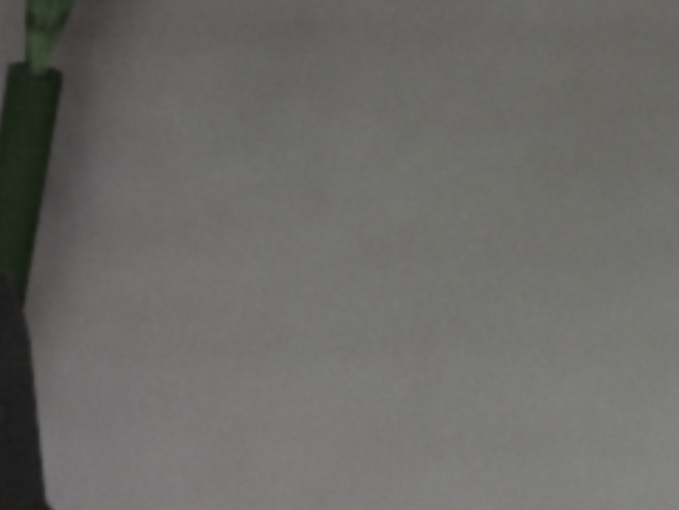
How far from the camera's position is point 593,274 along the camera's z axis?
14.9 centimetres

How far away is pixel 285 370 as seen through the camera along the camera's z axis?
158mm

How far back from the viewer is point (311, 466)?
160 mm

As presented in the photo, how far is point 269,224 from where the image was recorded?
154 millimetres

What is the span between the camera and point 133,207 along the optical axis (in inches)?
6.14

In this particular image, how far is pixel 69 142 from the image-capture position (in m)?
0.156

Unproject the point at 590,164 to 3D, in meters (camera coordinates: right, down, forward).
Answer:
(0.021, -0.008, 0.146)

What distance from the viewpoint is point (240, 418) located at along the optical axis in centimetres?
16.0

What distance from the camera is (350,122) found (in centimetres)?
14.9

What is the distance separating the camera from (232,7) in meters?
0.149
